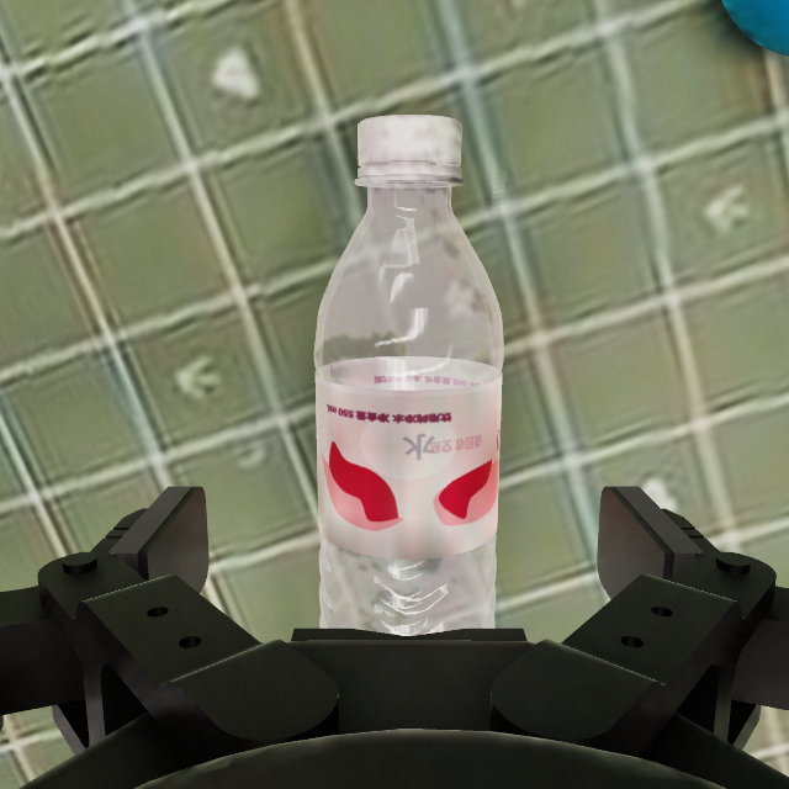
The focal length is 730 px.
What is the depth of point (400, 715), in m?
0.079
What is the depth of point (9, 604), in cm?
11.1
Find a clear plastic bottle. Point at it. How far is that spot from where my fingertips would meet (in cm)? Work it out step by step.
Where the fingertips would meet: at (402, 518), depth ≈ 16.5 cm
Clear plastic bottle: at (393, 364), depth ≈ 20.4 cm
Ahead = object depth - fingertip depth = 20.4 - 16.5 = 3.9 cm
Right of the fingertips ≈ -0.2 cm
Down from the fingertips ≈ -3.6 cm
Distance = sqrt(ahead^2 + right^2 + down^2) = sqrt(3.9^2 + (-0.2)^2 + (-3.6)^2) = 5.3 cm
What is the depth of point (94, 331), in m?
0.263
